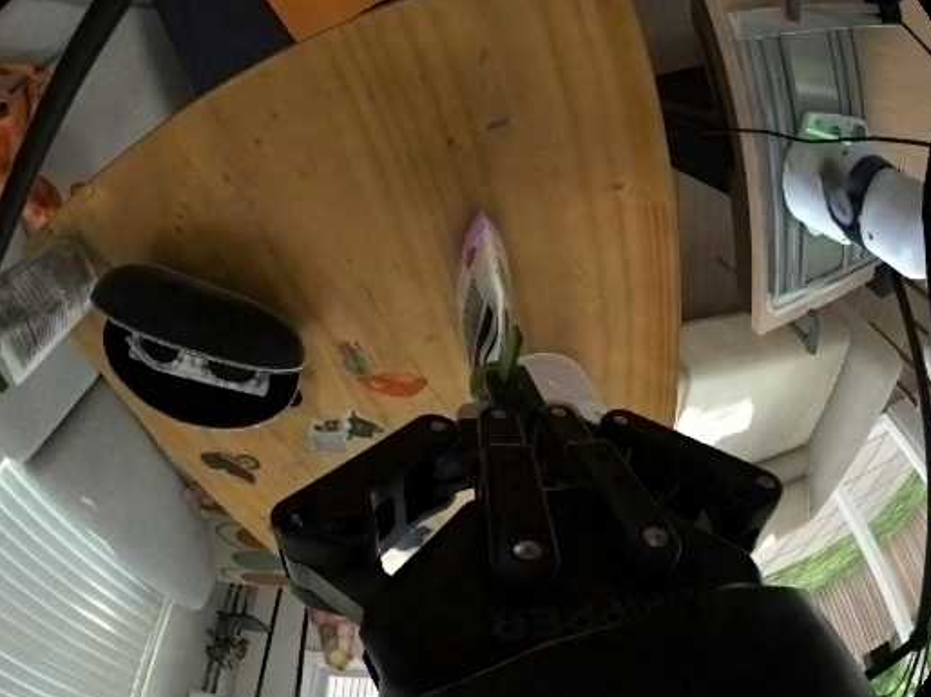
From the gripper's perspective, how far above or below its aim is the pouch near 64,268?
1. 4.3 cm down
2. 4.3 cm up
2

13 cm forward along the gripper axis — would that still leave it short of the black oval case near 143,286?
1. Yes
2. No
2

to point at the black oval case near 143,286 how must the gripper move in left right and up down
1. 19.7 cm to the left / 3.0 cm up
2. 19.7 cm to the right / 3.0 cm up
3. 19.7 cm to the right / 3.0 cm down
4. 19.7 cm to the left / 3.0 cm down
1

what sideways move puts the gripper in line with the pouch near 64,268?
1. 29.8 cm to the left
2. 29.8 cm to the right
1

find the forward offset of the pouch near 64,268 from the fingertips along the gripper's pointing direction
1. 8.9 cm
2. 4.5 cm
1

